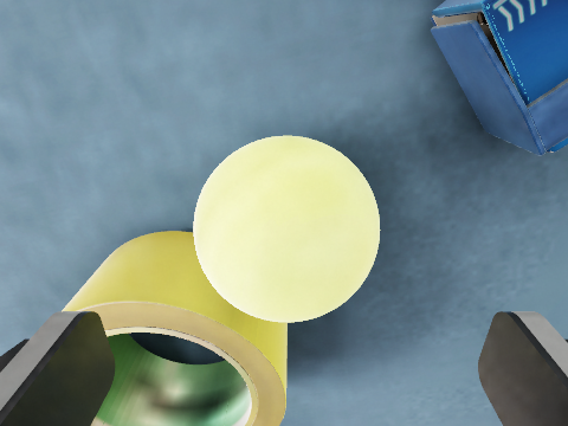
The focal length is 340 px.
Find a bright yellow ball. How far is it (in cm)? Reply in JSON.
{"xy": [291, 241], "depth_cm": 9.1}
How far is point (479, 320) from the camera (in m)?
0.19
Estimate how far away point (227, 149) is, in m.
0.14
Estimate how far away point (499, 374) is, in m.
0.07
